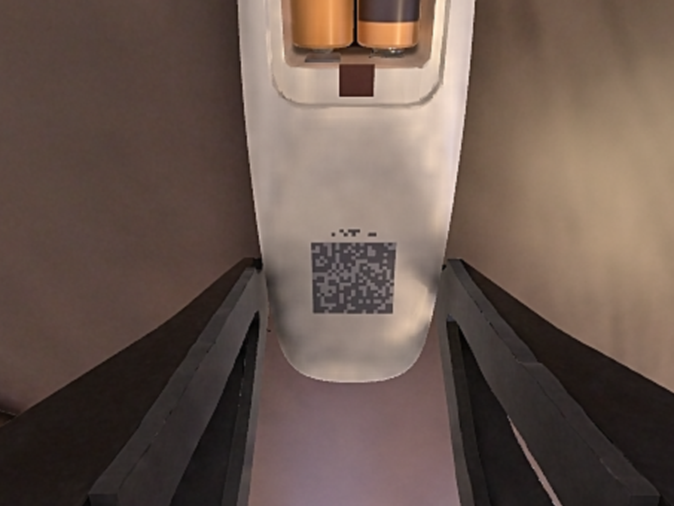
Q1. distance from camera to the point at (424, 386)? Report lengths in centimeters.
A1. 15 centimeters

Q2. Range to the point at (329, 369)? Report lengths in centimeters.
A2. 10 centimeters

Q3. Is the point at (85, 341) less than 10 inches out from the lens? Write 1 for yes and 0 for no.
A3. 1

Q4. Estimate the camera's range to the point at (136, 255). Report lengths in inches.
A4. 5 inches

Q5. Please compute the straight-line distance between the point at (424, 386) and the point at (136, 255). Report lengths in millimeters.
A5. 99 millimeters

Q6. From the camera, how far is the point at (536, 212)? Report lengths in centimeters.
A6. 12 centimeters

